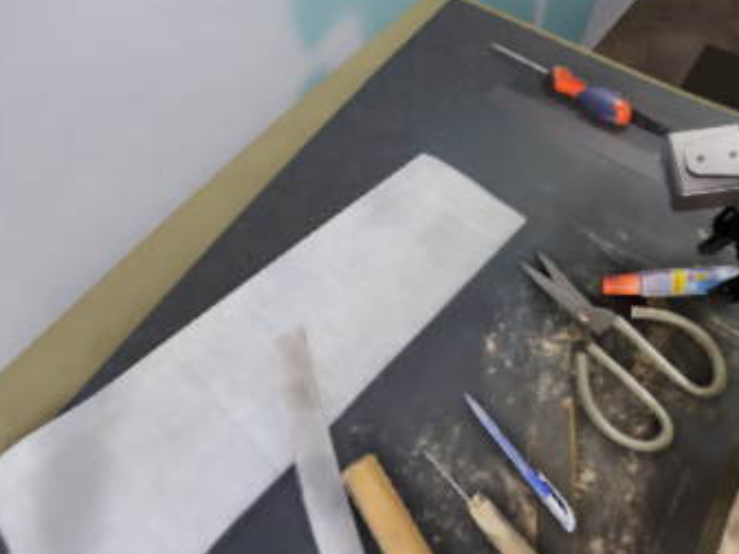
From the viewpoint of this photo, the white fabric sheet near (163,451) is 50.9 centimeters away.
From the viewpoint of this photo, the spot at pixel (256,311) is 53.8 centimeters away.
From the viewpoint of this photo, the spot at pixel (462,82) is 60.5 centimeters away.
